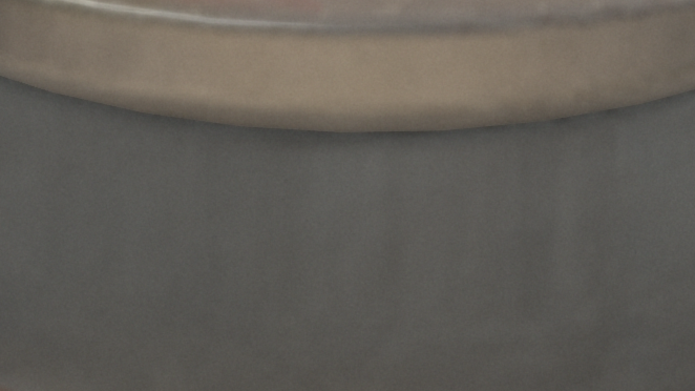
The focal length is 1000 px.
<question>How far is the point at <149, 185> from me, looking through this camera in millimeters? Tell me briefly.</question>
<answer>About 28 millimetres.</answer>
<question>Measure the straight-line distance from the point at <400, 374> to the point at <149, 185>. Measure in millimeters. Tell me briefly.</question>
<answer>About 10 millimetres.</answer>
<question>Estimate the distance that separates the point at <35, 7> and the point at <518, 237>. Measure in millimeters. Tell me briefly.</question>
<answer>Approximately 14 millimetres.</answer>
